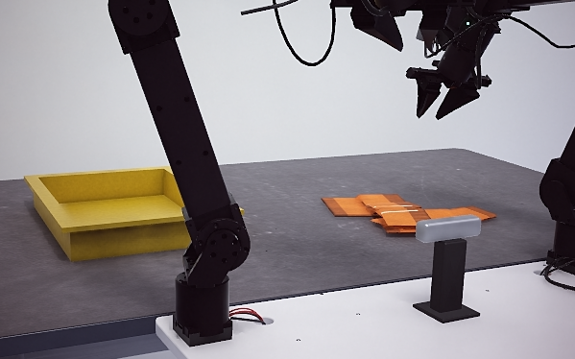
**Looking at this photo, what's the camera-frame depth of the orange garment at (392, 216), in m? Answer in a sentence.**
The estimated depth of the orange garment at (392, 216) from the camera is 1.29 m.

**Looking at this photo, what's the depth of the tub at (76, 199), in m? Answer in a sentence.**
The estimated depth of the tub at (76, 199) from the camera is 1.38 m.

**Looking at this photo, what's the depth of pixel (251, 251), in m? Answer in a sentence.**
The estimated depth of pixel (251, 251) from the camera is 1.15 m.

